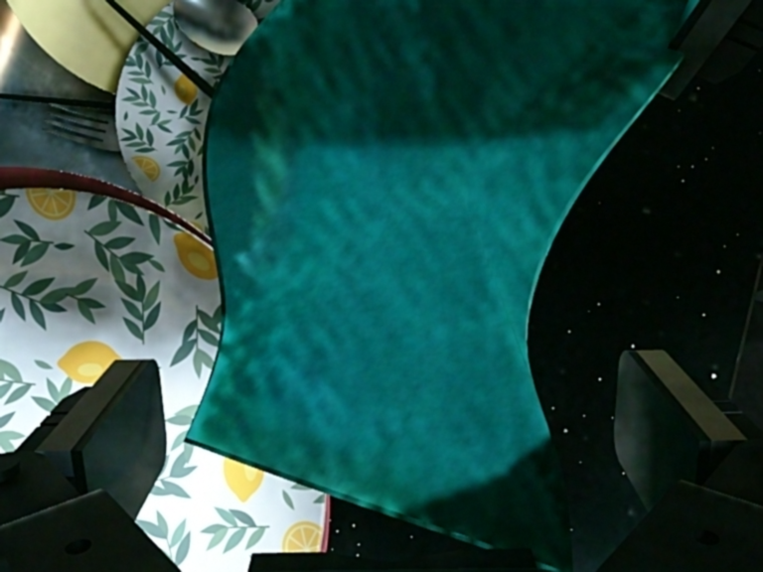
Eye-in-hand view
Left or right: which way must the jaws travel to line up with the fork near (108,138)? Easy: left.
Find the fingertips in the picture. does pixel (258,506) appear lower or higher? Pixel (258,506) is lower in the picture.
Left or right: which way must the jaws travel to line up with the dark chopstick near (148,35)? Easy: left.
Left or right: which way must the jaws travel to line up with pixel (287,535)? Easy: left.
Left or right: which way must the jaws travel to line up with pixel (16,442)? Easy: left.
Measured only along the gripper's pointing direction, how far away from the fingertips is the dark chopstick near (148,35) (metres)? Approx. 0.392m.
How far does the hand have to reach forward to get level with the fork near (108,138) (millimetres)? Still 395mm.
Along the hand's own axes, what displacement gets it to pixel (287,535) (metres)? Go 0.032m left, 0.086m down and 0.076m forward.
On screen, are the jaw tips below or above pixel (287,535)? In the photo, the jaw tips are above pixel (287,535).
